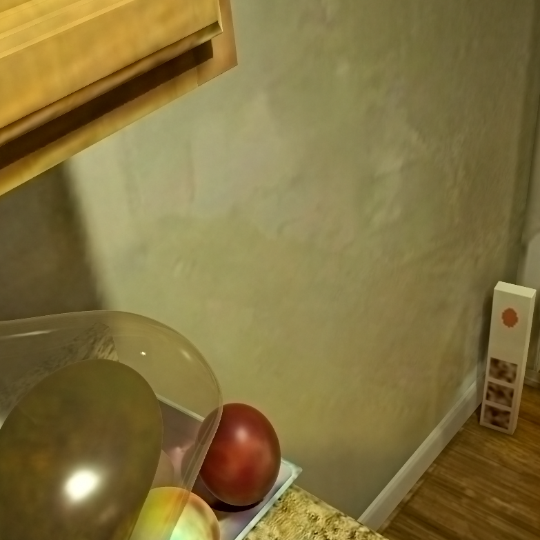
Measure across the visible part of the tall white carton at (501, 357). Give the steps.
Actual size: about 9.1 cm
Edges: (487, 355), (526, 361)
Size in the image = sqrt((526 - 487)^2 + (361 - 355)^2) = 39 px
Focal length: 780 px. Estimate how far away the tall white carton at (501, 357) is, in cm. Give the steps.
Depth = focal length * actual size / size in the image = 780 * 9.1 / 39 = 182.0 cm
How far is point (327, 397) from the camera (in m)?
1.441
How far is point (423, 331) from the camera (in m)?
1.677
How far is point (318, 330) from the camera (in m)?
1.332
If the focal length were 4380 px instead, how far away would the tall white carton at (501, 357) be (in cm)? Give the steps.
Depth = focal length * actual size / size in the image = 4380 * 9.1 / 39 = 1022.0 cm
